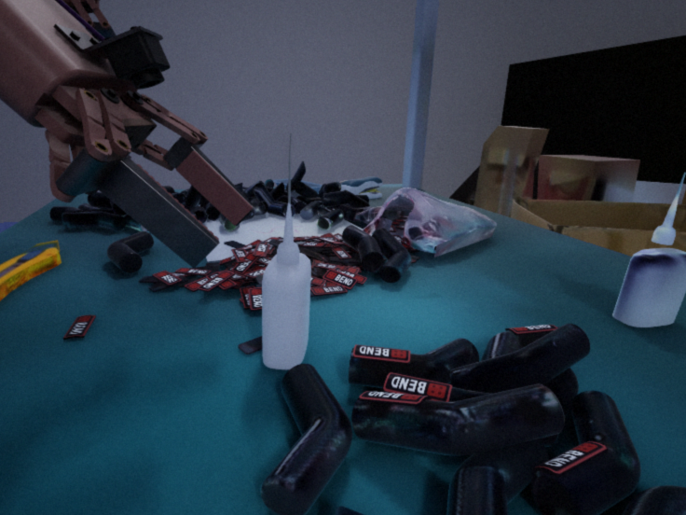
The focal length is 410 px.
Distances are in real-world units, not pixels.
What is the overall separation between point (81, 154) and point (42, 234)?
1.535 ft

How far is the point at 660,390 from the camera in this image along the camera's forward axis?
262 mm

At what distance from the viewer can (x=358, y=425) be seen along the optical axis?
204 mm

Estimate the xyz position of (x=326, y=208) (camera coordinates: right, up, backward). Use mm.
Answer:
(-26, 77, -649)

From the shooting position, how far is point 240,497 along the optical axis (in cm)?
18.1

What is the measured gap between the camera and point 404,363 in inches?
9.63

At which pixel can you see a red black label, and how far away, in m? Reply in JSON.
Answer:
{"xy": [352, 276], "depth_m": 0.418}

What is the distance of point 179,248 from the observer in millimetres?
219

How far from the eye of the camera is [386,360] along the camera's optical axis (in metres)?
0.25

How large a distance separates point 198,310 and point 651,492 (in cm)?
31.4

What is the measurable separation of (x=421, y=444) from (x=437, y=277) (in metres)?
0.27

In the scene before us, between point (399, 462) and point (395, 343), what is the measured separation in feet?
0.37

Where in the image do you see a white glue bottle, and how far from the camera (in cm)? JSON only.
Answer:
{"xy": [291, 282], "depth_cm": 24.8}

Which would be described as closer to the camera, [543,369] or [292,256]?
[543,369]

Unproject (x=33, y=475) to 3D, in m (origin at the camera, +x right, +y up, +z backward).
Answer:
(-0.142, -0.100, -0.189)

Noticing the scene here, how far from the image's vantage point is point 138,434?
215 millimetres

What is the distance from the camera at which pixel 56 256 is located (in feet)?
1.44

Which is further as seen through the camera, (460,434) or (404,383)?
(404,383)

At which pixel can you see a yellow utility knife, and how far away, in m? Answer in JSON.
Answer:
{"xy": [34, 257], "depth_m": 0.425}

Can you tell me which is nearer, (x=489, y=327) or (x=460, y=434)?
(x=460, y=434)
